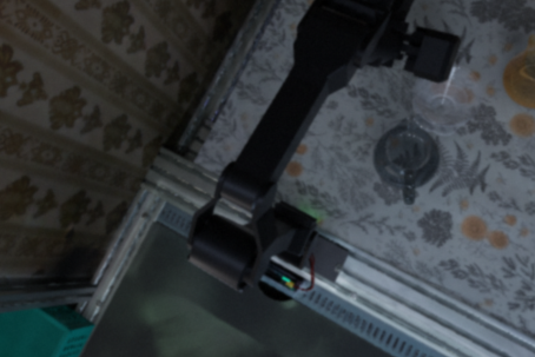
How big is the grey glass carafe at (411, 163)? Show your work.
Actual span ≈ 10.8 cm
Opposite edges: (383, 134), (429, 181)
Span in the image = sqrt((429 - 383)^2 + (181 - 134)^2) = 66 px
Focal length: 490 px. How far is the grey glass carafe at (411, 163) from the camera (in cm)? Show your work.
Distance = focal length * actual span / span in the image = 490 * 10.8 / 66 = 80.2 cm
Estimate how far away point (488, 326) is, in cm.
78.0
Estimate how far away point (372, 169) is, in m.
0.862
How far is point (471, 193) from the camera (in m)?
0.819
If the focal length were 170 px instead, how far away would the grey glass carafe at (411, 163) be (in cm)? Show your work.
Distance = focal length * actual span / span in the image = 170 * 10.8 / 66 = 27.8 cm
